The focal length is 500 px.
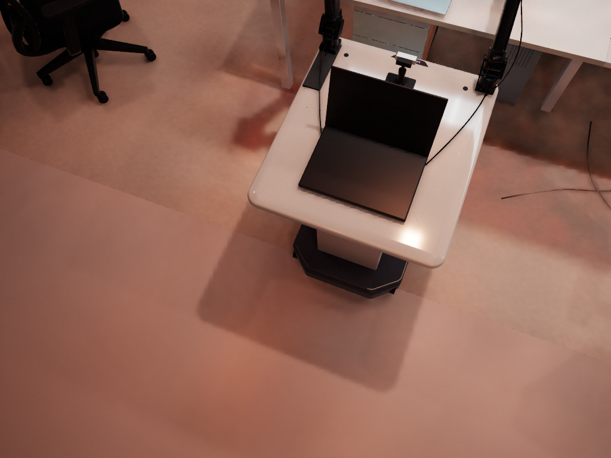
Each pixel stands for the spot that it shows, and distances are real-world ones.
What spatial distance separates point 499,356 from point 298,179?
4.028 ft

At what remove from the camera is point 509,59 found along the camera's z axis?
2426mm

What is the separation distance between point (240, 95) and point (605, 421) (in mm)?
2355

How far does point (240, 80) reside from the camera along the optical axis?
2838 millimetres

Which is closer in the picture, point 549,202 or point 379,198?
point 379,198

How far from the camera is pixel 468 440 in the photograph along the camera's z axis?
2.05 m

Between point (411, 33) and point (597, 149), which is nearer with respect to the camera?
point (411, 33)

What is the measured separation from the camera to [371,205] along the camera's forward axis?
5.398ft

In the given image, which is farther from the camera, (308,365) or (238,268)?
(238,268)

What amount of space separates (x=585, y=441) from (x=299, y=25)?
257.4 centimetres

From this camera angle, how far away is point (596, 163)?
8.275ft

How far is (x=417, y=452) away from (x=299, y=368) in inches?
23.33

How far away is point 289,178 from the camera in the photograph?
5.647 ft

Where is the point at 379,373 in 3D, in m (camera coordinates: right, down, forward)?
(0.325, 0.633, 2.174)

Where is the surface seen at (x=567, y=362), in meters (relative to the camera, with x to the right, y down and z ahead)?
(1.134, 0.578, 2.154)

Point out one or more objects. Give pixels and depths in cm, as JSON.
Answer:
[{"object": "open laptop", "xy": [362, 165], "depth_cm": 170.6}, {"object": "chair", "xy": [75, 22], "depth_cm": 238.5}]

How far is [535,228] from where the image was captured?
2.40 metres

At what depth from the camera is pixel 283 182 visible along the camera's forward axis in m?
1.72
